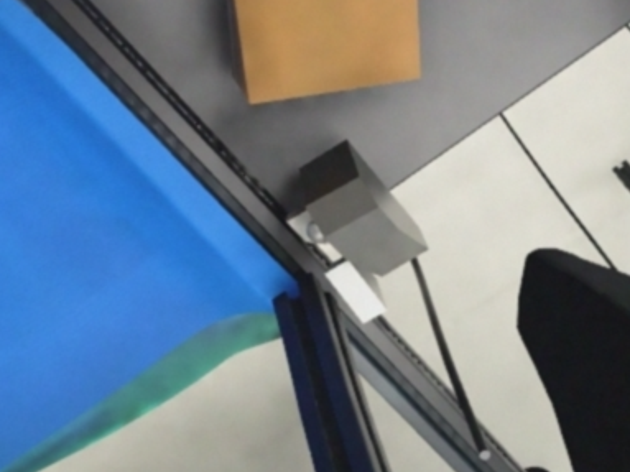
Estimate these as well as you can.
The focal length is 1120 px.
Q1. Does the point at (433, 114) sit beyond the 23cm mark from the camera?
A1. yes

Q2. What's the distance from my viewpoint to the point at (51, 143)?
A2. Depth: 41.2cm.

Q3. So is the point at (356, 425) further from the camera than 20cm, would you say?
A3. yes

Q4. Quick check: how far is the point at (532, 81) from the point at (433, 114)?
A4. They're about 4.0cm apart.

